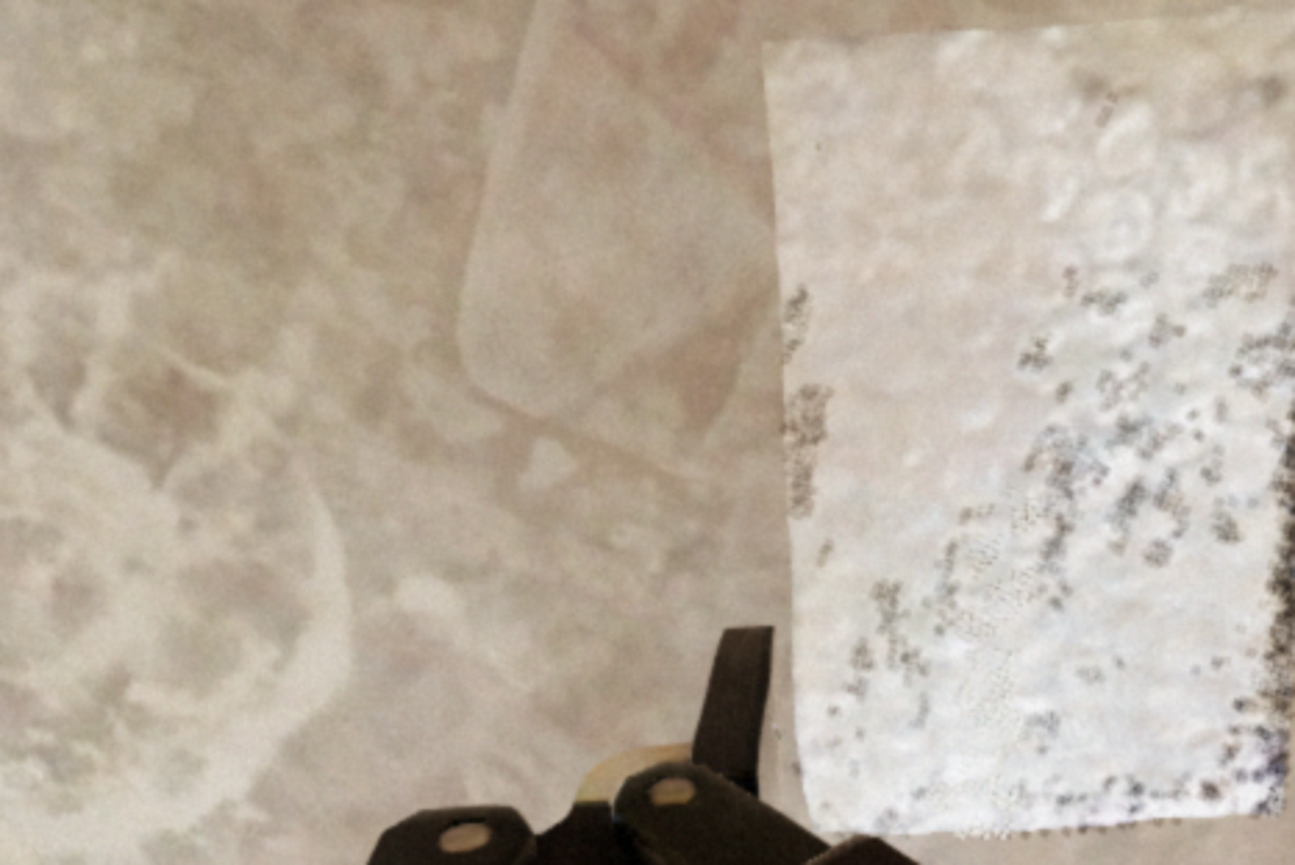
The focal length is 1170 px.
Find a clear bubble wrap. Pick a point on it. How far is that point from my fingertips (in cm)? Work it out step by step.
Where the fingertips would meet: pixel (1089, 641), depth ~ 16.6 cm
Clear bubble wrap: pixel (1137, 532), depth ~ 17.8 cm
Ahead = object depth - fingertip depth = 17.8 - 16.6 = 1.2 cm
Right of the fingertips ~ 1.0 cm
Down from the fingertips ~ -1.5 cm
Distance = sqrt(ahead**2 + right**2 + down**2) = sqrt(1.2**2 + 1.0**2 + (-1.5)**2) = 2.2 cm
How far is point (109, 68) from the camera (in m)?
0.176
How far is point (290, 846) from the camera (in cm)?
21.4
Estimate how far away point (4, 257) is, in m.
0.184
